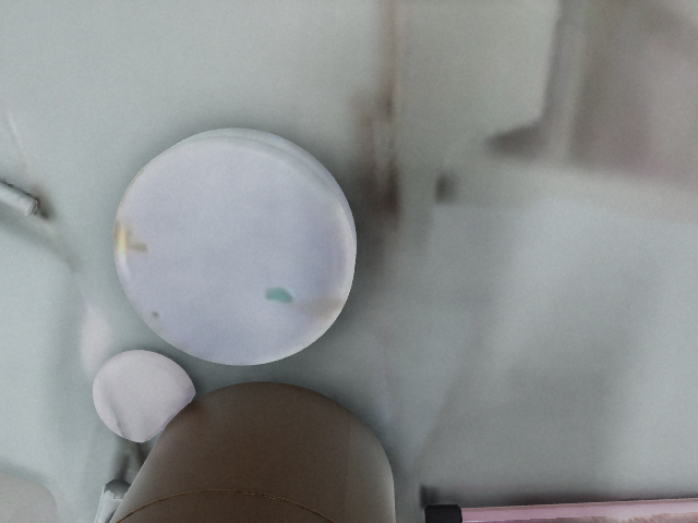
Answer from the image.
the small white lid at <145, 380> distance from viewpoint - 21 cm
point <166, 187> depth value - 18 cm
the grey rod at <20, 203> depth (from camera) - 19 cm
